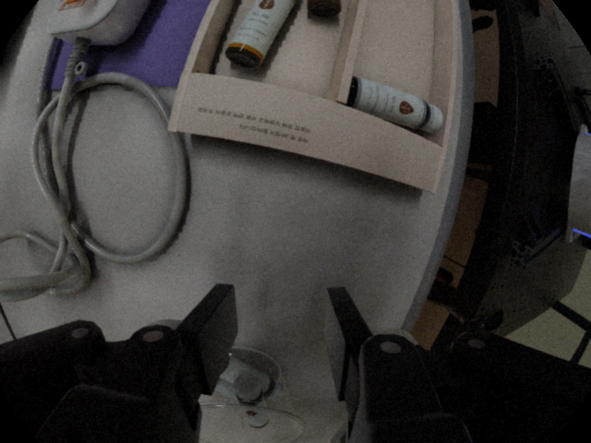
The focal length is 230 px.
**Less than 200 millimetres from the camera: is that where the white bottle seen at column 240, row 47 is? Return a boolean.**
true

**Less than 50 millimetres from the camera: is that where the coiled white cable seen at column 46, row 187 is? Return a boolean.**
false

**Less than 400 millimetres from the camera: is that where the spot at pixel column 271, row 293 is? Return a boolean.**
true

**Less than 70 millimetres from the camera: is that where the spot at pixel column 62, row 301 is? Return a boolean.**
false

